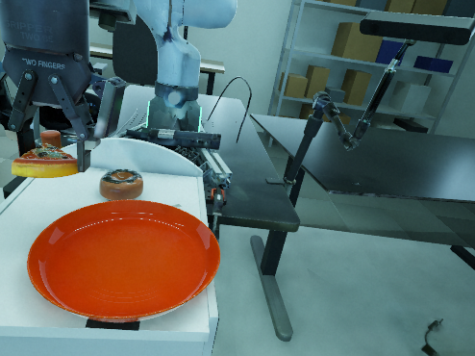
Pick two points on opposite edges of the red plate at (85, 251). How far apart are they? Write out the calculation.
Actual size ≈ 18.1 cm
Edges: (27, 261), (219, 261)
Size in the image = 219 - 27 = 192 px
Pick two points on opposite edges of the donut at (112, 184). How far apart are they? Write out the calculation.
Actual size ≈ 5.8 cm
Edges: (99, 184), (143, 184)
Size in the image = 143 - 99 = 44 px
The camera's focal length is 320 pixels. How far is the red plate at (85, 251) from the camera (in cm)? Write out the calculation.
Distance from the camera = focal length * actual size / size in the image = 320 * 18.1 / 192 = 30.2 cm
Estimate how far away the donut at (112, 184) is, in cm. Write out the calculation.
Distance from the camera = focal length * actual size / size in the image = 320 * 5.8 / 44 = 42.2 cm
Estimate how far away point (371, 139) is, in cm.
138.3
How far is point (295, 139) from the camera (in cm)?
123.7
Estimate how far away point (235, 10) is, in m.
0.76
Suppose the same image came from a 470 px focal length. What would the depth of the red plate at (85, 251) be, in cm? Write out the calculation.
Distance from the camera = focal length * actual size / size in the image = 470 * 18.1 / 192 = 44.3 cm
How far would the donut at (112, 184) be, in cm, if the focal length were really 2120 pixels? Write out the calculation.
Distance from the camera = focal length * actual size / size in the image = 2120 * 5.8 / 44 = 279.5 cm
